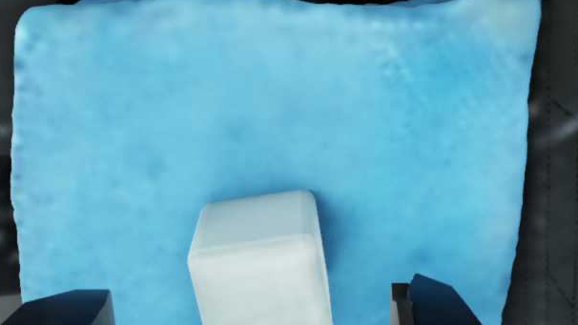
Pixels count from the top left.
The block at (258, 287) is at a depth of 0.125 meters.
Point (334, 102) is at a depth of 0.137 meters.
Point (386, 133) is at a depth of 0.140 meters.
